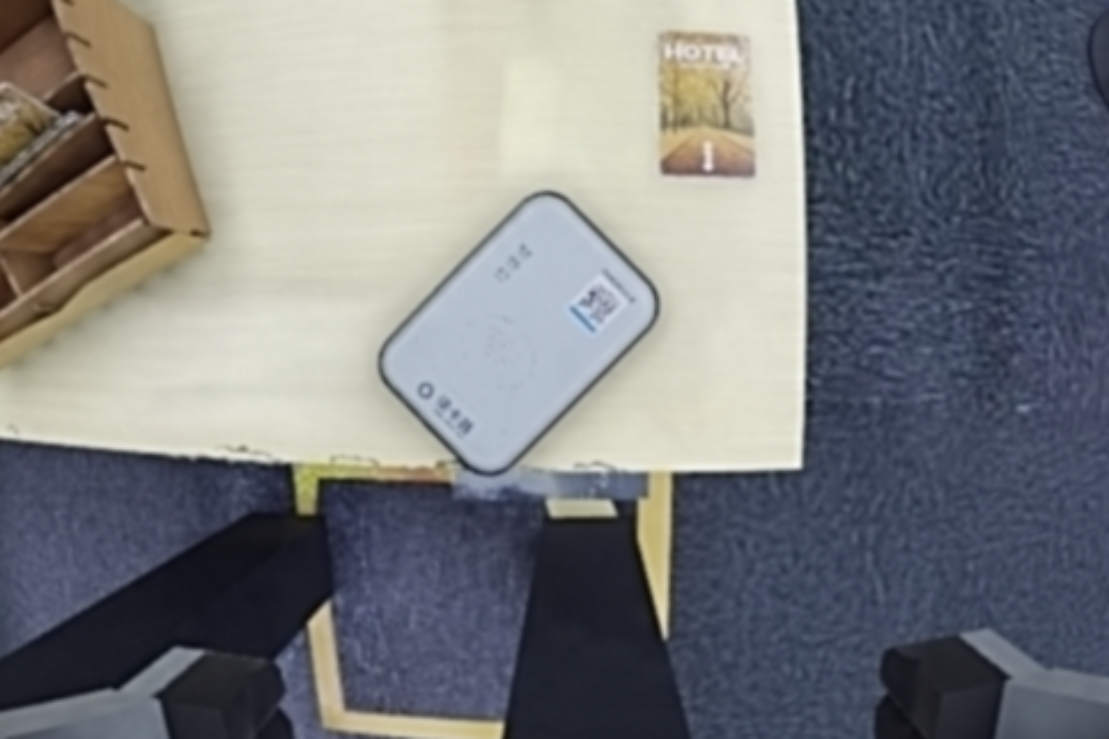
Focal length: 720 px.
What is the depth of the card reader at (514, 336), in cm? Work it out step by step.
Actual span: about 13.3 cm
Opposite edges: (425, 426), (610, 241)
Span in pixels = sqrt((610 - 425)^2 + (426 - 241)^2) = 262 px
Distance = focal length * actual span / span in pixels = 720 * 13.3 / 262 = 36.5 cm
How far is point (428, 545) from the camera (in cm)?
111.1
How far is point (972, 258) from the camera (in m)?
1.128
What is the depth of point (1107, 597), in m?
1.150
